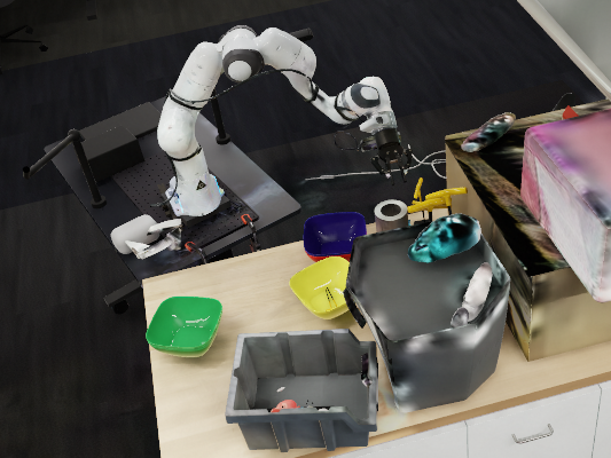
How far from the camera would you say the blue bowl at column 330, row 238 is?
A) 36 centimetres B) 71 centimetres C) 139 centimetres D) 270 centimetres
D) 270 centimetres
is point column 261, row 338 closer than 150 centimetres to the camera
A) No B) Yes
A) No
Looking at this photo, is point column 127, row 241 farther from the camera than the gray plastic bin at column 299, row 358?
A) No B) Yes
B) Yes
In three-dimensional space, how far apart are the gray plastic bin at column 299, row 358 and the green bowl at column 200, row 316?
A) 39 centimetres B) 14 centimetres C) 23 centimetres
A) 39 centimetres
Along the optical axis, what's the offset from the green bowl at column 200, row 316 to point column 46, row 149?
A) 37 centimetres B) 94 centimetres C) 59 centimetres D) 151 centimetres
B) 94 centimetres
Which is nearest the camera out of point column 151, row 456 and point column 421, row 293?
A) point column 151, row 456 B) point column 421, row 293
B) point column 421, row 293
